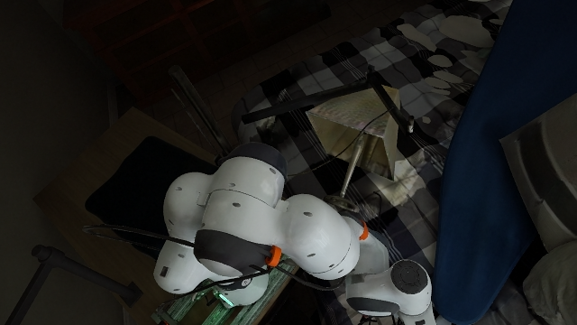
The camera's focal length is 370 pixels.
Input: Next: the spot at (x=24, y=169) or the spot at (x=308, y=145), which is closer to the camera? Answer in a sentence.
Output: The spot at (x=24, y=169) and the spot at (x=308, y=145) differ in depth, and the closer of them is the spot at (x=308, y=145).
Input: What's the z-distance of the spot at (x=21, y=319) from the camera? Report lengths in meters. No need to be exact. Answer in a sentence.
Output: The spot at (x=21, y=319) sits 0.9 m from the camera.
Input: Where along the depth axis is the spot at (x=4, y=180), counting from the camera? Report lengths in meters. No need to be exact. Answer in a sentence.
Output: From where the picture was taken, the spot at (x=4, y=180) is about 1.6 m away.
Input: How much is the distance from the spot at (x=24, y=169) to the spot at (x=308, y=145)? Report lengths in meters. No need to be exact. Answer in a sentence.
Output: Measured point to point, the spot at (x=24, y=169) and the spot at (x=308, y=145) are 1.4 m apart.
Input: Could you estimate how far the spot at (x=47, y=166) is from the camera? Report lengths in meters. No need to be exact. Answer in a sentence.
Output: The spot at (x=47, y=166) appears at a camera distance of 1.9 m.
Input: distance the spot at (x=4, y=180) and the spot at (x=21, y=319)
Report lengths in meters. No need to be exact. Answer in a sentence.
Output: Going straight from the spot at (x=4, y=180) to the spot at (x=21, y=319) covers 0.9 m.
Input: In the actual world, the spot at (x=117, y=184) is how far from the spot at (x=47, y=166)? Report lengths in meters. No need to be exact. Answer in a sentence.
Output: Going straight from the spot at (x=117, y=184) to the spot at (x=47, y=166) covers 0.9 m.
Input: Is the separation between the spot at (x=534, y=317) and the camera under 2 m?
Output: yes
